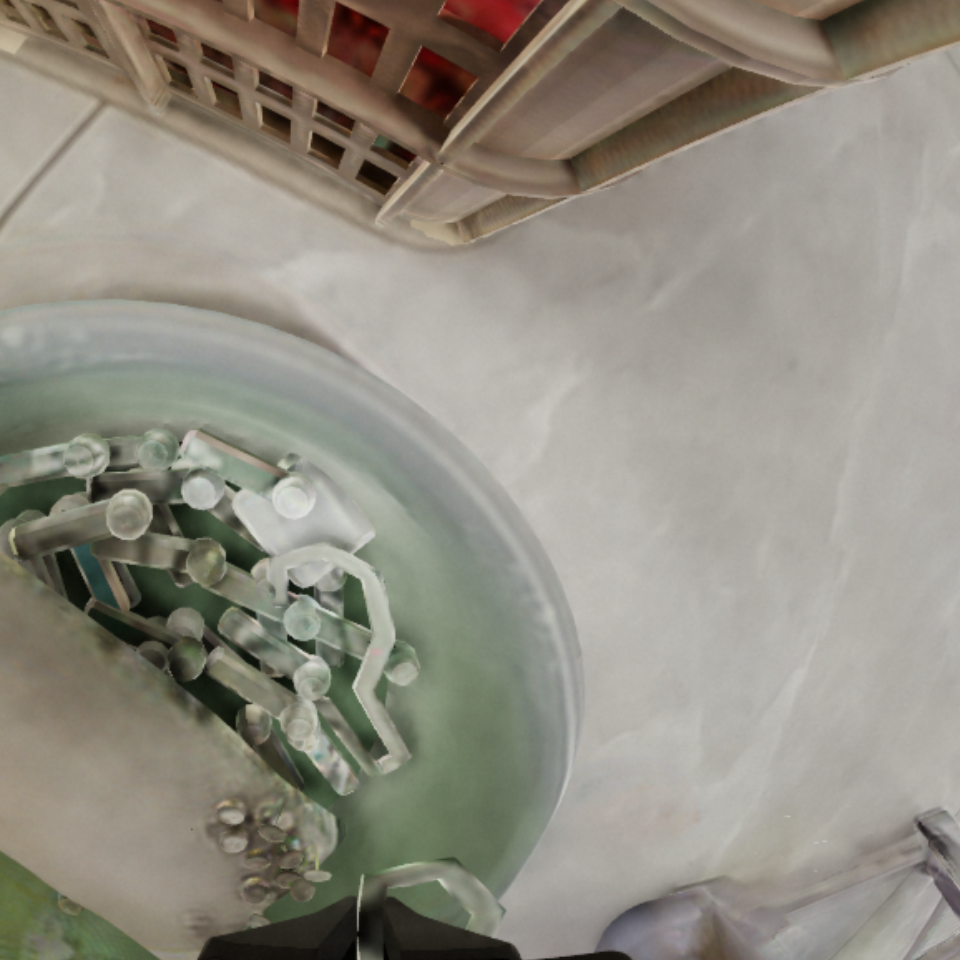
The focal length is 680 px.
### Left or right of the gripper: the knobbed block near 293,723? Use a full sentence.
Relative to my fingers, the knobbed block near 293,723 is on my left.

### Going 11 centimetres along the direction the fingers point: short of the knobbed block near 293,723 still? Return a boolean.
false

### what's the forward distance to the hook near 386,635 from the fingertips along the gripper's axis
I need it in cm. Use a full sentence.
The along-axis distance from the fingertips to the hook near 386,635 works out to 7.3 centimetres.

